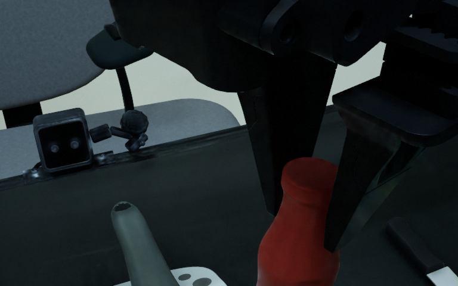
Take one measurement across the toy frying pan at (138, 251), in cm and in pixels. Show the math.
Real size ≈ 2.2 cm
Edge pixels: (124, 257), (155, 241)
Apparent size = √((155 − 124)² + (257 − 241)²) = 35 px
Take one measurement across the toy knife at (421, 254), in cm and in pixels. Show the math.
Real size ≈ 1.5 cm
Edge pixels: (412, 263), (427, 249)
Apparent size = √((427 − 412)² + (263 − 249)²) = 21 px
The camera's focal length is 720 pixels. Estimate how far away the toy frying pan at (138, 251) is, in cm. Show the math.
Depth = focal length × real size / apparent size = 720 × 2.2 / 35 = 45.3 cm
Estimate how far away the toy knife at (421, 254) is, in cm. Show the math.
Depth = focal length × real size / apparent size = 720 × 1.5 / 21 = 51.4 cm
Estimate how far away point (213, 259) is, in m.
0.540
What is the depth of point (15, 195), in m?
0.616
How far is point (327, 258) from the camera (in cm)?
25.0
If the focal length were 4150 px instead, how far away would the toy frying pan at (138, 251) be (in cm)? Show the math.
Depth = focal length × real size / apparent size = 4150 × 2.2 / 35 = 260.9 cm
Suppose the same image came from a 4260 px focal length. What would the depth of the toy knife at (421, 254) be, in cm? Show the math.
Depth = focal length × real size / apparent size = 4260 × 1.5 / 21 = 304.3 cm
